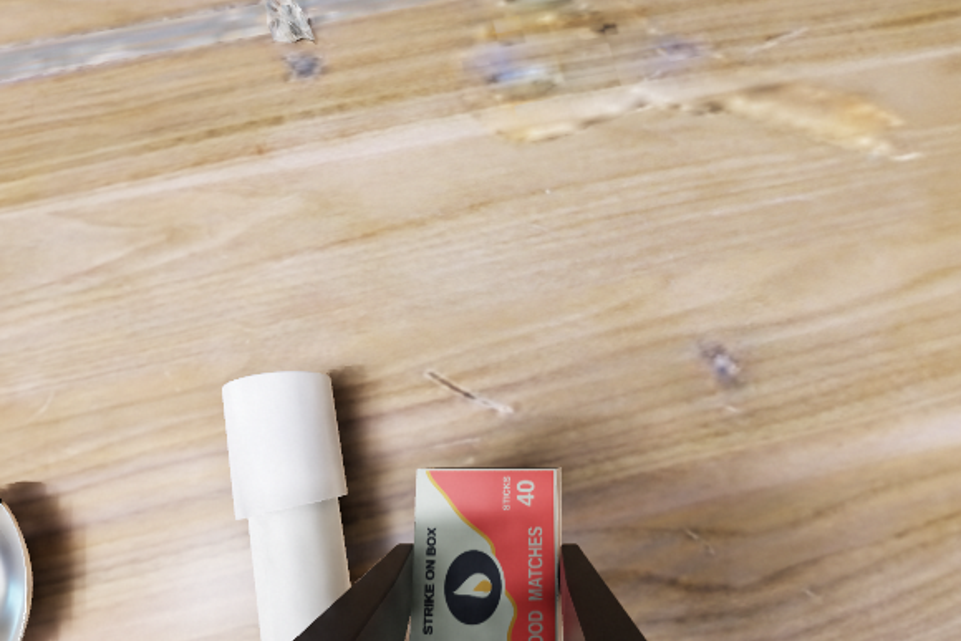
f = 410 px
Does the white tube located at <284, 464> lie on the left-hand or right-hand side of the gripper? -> Left
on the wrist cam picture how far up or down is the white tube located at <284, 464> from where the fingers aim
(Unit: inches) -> Up by 0.3 inches
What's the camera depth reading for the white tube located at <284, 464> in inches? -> 5.1 inches
